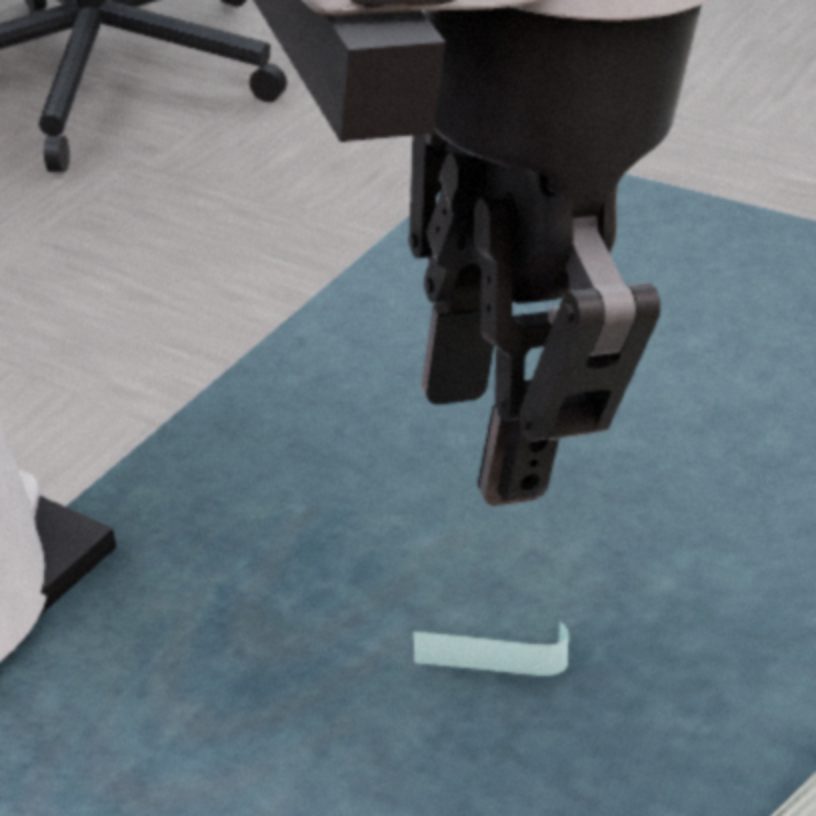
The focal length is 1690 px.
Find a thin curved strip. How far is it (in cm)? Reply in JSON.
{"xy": [549, 657], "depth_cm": 71.3}
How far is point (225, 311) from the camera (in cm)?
226.4
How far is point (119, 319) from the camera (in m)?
2.277
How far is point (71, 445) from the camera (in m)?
2.083
